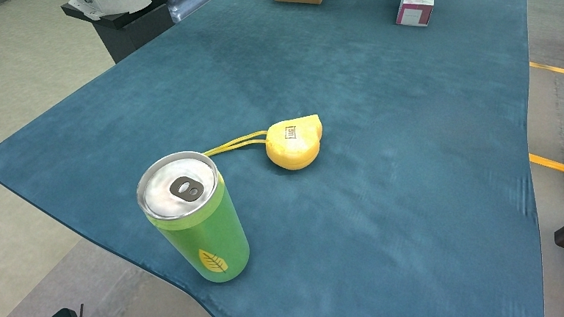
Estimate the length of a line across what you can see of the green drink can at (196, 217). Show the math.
Actual size: about 5.3 cm
Endpoints: (167, 239), (229, 195)
Apparent size = sqrt((229 - 167)^2 + (239 - 195)^2) = 76 px
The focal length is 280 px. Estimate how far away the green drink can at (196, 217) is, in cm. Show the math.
Depth = focal length * actual size / apparent size = 280 * 5.3 / 76 = 19.5 cm
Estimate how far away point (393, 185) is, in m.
0.353
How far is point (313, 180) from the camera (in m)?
0.363
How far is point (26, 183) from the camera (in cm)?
38.8
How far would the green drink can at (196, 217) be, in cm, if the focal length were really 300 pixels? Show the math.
Depth = focal length * actual size / apparent size = 300 * 5.3 / 76 = 20.9 cm
